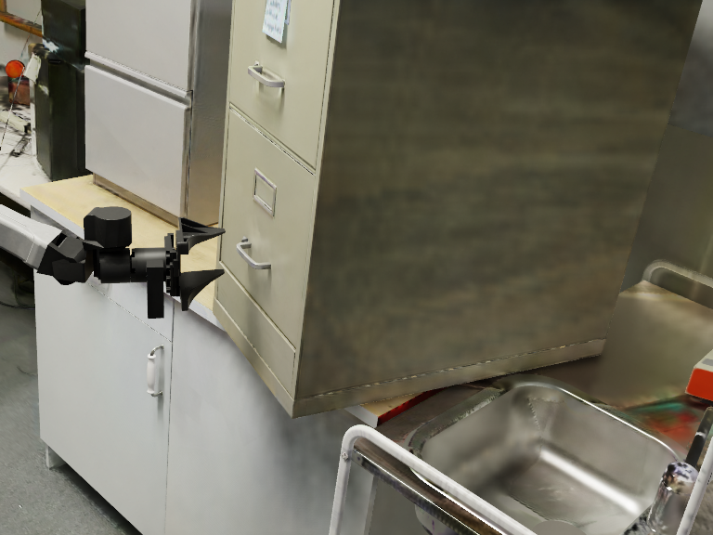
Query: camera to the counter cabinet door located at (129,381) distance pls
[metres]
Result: 2.15
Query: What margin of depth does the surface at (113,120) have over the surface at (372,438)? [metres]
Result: 0.76
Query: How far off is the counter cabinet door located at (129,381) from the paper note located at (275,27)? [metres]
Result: 1.09
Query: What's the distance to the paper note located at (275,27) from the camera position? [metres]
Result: 1.37
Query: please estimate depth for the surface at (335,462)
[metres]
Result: 1.68
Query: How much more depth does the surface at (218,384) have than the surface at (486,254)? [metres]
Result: 0.34
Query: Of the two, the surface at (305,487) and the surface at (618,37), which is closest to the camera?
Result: surface at (618,37)
